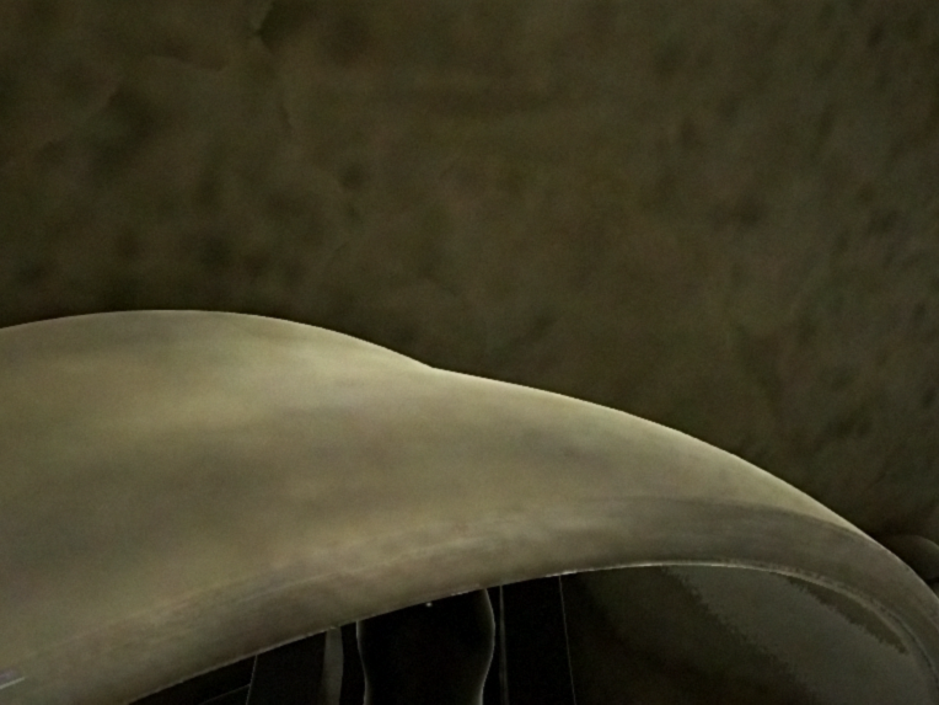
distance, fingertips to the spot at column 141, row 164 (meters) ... 0.064
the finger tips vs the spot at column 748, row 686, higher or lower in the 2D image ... higher
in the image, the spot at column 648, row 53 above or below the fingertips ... above
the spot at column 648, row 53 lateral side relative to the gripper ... right
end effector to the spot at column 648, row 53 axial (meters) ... 0.047
